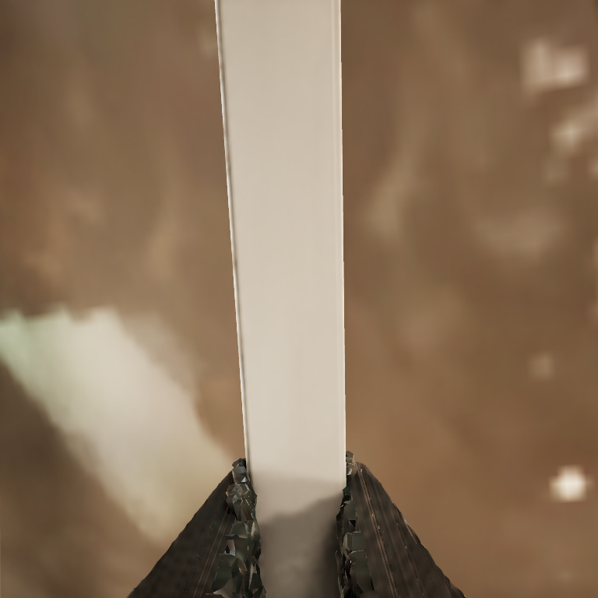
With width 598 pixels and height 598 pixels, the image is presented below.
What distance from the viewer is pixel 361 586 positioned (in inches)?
2.51

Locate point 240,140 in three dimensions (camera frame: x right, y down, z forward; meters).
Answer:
(-0.006, -0.017, 0.071)

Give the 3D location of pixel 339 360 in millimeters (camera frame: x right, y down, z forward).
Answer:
(5, 7, 80)

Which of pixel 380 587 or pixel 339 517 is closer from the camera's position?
pixel 380 587

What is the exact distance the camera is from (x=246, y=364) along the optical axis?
0.080 m

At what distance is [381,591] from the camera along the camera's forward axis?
0.061 meters

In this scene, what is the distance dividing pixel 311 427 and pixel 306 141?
34 mm

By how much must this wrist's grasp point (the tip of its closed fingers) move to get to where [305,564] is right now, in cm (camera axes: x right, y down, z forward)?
(0.1, 0.6, -1.1)

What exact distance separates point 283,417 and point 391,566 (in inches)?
0.90

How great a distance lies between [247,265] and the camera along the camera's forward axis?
0.076 metres

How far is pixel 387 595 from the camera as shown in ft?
0.199

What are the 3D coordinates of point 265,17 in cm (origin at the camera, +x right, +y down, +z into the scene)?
(-0.3, -2.8, 6.7)

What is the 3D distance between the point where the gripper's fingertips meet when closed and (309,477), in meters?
0.017

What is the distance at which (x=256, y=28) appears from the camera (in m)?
0.068

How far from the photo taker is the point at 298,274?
76 mm

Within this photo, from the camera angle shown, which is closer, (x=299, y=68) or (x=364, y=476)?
(x=299, y=68)

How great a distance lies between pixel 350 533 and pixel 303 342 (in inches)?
0.84

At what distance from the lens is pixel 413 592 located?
0.199 feet

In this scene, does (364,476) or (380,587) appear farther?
(364,476)

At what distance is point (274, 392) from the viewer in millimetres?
81
